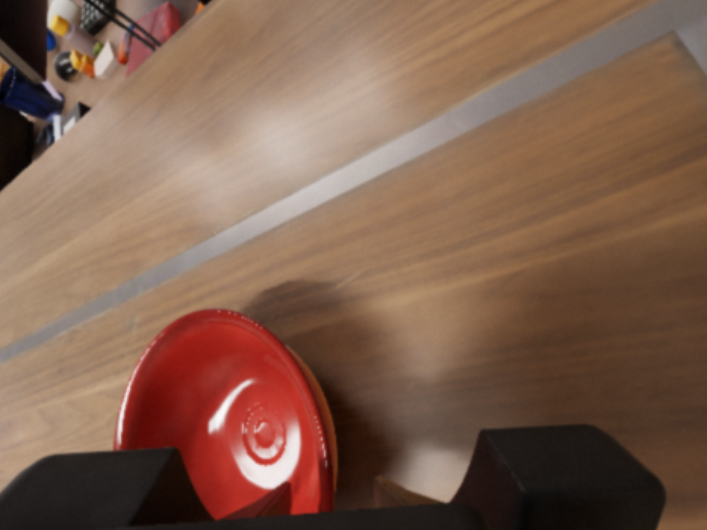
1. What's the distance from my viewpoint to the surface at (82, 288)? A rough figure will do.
Approximately 14 in.
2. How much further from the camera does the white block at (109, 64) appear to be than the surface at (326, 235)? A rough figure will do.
Estimated 17 in.
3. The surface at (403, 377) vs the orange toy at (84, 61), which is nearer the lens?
The surface at (403, 377) is closer to the camera.
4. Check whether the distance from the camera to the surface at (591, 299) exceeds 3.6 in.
Yes.
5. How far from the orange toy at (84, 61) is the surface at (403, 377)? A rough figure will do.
Around 36 in.
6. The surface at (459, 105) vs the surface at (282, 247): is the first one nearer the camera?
Yes.
